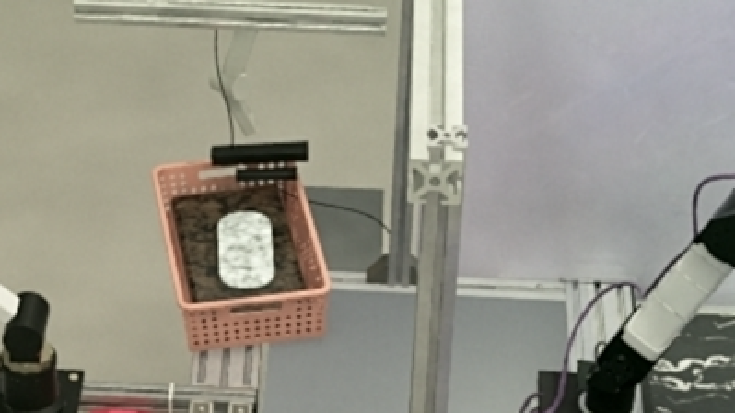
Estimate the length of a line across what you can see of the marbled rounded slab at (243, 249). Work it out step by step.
True span ~ 7.3 cm
Opposite edges: (219, 249), (272, 249)
Span in pixels = 272 - 219 = 53 px
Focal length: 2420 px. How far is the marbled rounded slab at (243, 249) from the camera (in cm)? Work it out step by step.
Depth = focal length * true span / span in pixels = 2420 * 7.3 / 53 = 333.3 cm
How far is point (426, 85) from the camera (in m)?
1.89
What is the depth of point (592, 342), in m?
3.25
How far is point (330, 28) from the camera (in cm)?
312.4
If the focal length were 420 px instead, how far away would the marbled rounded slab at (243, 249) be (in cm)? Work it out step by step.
Depth = focal length * true span / span in pixels = 420 * 7.3 / 53 = 57.8 cm
